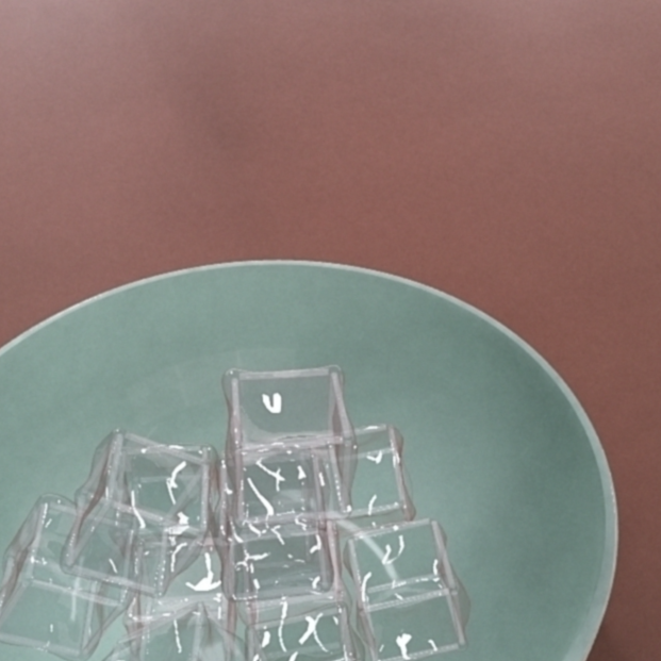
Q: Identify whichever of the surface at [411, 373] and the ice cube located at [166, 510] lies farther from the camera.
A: The surface at [411, 373]
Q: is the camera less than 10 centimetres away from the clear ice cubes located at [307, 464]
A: No
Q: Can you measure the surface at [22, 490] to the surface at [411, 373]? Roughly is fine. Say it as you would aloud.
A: Ten centimetres
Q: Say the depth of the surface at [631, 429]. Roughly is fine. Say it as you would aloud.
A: Twenty-four centimetres
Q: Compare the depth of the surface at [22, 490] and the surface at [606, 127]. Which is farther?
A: The surface at [606, 127]
